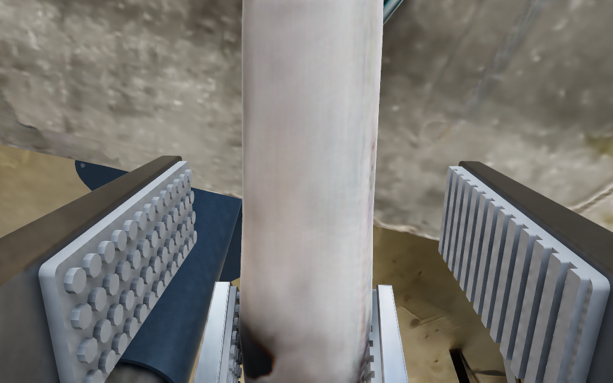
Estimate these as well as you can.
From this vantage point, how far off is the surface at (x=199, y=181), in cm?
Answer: Maybe 20.0 cm.
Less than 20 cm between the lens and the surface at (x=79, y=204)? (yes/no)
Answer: Yes
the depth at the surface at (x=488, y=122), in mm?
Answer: 182 mm.
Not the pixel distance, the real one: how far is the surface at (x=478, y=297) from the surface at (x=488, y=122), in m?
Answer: About 0.124 m.
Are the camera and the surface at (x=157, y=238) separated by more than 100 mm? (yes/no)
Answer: No
